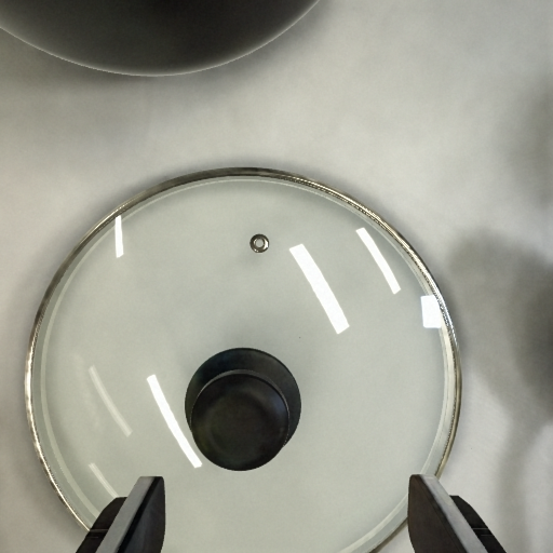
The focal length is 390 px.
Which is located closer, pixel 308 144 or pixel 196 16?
pixel 196 16

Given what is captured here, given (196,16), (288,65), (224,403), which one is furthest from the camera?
(288,65)

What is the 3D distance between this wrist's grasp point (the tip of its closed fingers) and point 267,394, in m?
0.051

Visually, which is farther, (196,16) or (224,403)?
(224,403)

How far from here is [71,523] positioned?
0.237 meters

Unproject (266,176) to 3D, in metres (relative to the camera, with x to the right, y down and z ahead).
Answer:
(-0.006, -0.054, 0.213)

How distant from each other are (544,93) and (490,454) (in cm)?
21.6

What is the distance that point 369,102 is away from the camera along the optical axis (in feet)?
0.735

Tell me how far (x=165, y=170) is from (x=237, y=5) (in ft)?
0.323

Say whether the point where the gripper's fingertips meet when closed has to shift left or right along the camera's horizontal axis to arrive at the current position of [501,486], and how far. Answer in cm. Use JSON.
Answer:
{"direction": "right", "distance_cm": 13.5}

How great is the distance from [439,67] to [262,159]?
4.47 inches

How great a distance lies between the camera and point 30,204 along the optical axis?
22.5 cm

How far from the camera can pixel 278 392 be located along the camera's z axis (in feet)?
0.585

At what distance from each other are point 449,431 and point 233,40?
0.762 ft

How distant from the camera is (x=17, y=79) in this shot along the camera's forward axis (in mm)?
221

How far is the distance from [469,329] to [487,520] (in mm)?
119

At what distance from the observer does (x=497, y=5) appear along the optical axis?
22.2cm

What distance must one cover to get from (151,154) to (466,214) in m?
0.186

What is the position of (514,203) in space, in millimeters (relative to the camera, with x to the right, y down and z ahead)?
(140, -43, 229)

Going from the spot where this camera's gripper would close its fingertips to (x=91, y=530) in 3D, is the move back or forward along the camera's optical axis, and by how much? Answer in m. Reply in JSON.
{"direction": "back", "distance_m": 0.030}

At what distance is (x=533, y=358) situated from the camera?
0.234 m

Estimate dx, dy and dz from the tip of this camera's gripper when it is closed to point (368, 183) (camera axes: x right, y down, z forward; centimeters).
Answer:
(5.1, -12.2, 10.0)

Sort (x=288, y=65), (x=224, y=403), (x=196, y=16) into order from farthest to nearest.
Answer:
1. (x=288, y=65)
2. (x=224, y=403)
3. (x=196, y=16)

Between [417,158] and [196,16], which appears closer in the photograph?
[196,16]

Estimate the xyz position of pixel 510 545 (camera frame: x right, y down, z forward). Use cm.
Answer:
(14.5, 16.7, 24.1)

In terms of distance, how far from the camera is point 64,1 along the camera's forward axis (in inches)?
5.20

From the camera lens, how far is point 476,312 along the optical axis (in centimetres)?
23.2
